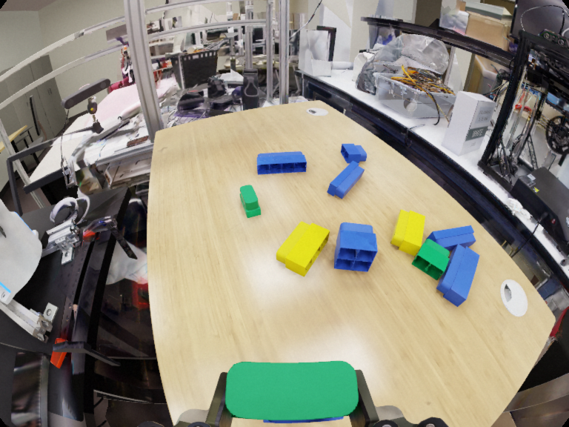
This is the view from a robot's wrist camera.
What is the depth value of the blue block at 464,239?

41.7 centimeters

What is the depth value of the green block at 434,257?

38.5 centimeters

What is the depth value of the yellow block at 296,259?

39.3 centimeters

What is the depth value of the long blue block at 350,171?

57.2 centimeters

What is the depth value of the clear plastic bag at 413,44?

64.5 centimeters

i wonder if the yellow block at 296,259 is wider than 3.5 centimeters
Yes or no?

Yes

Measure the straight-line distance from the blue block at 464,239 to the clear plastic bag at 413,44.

72.0 centimeters

